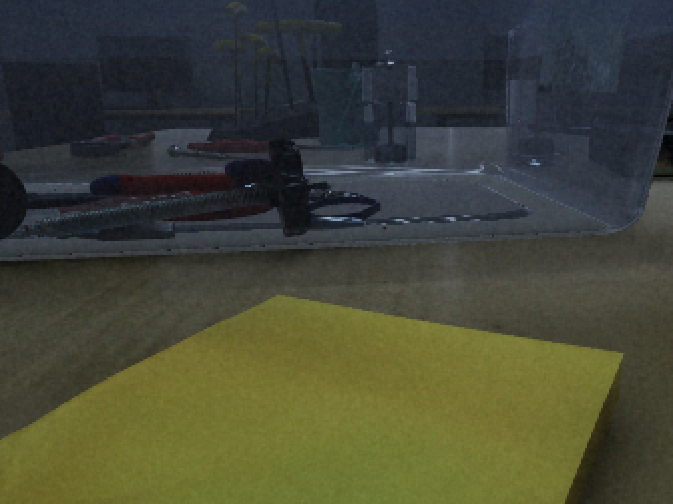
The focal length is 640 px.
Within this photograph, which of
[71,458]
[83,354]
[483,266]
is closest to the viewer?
[71,458]

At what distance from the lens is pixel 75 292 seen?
7.95 inches

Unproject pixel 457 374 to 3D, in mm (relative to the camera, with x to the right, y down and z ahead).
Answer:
(20, 21, 105)

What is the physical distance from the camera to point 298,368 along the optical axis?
0.113 m

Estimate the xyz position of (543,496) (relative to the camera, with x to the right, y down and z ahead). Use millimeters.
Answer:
(25, 30, 75)

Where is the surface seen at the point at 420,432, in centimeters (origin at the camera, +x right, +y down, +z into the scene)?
(1.2, 2.6, 9.1)

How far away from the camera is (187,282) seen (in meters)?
0.208

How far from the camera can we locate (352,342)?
0.398 ft

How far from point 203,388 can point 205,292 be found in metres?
0.091

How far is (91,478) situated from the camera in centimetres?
8.9

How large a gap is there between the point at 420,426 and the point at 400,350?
0.99 inches

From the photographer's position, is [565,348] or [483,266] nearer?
[565,348]

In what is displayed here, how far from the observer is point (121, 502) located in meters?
0.084

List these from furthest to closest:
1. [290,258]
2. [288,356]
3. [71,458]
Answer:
[290,258] > [288,356] > [71,458]

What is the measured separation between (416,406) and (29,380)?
86mm

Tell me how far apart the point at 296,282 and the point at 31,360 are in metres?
0.076

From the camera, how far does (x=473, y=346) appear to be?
11.5 centimetres

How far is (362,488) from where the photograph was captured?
3.19 inches

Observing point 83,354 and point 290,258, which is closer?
point 83,354

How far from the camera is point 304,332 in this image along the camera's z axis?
0.415 feet

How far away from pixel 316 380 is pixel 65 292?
121 millimetres

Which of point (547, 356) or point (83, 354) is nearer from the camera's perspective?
point (547, 356)
